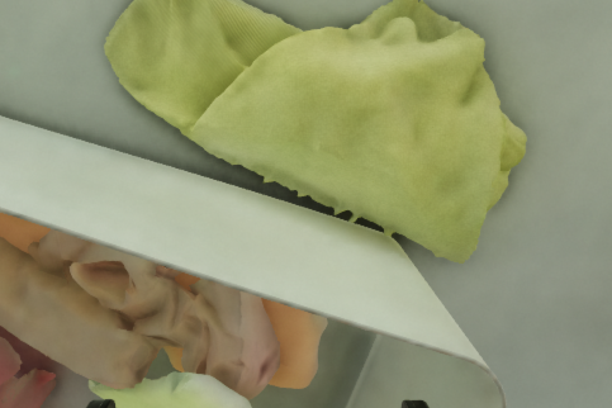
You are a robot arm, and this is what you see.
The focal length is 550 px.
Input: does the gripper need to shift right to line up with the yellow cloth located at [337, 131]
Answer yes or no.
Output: Yes
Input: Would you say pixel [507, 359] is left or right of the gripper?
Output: Right
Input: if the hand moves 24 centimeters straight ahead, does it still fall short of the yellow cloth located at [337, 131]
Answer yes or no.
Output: No
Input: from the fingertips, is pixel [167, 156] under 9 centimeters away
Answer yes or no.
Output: No
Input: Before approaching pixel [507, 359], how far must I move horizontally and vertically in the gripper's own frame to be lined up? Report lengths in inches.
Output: Right: 6.7 inches, down: 3.3 inches
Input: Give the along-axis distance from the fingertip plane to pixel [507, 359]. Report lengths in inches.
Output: 7.9 inches
